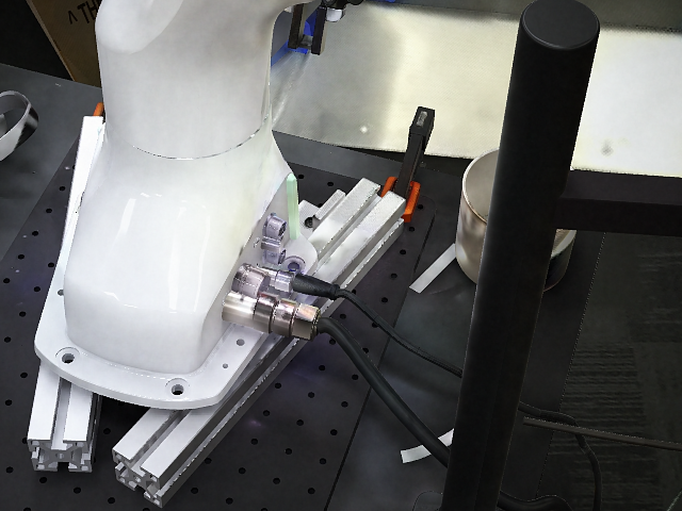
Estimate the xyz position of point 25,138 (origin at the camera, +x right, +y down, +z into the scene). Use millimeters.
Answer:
(-251, -93, 1168)

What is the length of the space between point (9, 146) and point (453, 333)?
383mm

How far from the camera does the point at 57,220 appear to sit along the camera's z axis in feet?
3.822

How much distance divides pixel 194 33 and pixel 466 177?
32.9cm

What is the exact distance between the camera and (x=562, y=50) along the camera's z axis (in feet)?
2.053

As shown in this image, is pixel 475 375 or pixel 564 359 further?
pixel 564 359

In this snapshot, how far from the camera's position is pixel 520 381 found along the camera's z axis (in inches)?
32.42

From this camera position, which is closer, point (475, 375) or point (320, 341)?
point (475, 375)

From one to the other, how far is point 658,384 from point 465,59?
0.600m

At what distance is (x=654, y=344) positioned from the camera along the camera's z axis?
2058 millimetres

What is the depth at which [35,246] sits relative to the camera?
1147 mm

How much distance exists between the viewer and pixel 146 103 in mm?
913

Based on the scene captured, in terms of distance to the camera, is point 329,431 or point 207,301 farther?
point 329,431

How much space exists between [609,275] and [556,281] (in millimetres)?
1012

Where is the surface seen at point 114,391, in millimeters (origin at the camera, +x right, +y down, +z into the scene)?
(-152, 91, 986)

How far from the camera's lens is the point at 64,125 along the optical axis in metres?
1.251

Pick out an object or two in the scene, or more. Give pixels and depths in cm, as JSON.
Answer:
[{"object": "flat paper strip", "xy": [420, 280], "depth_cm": 115.0}]

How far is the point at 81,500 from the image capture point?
39.48 inches
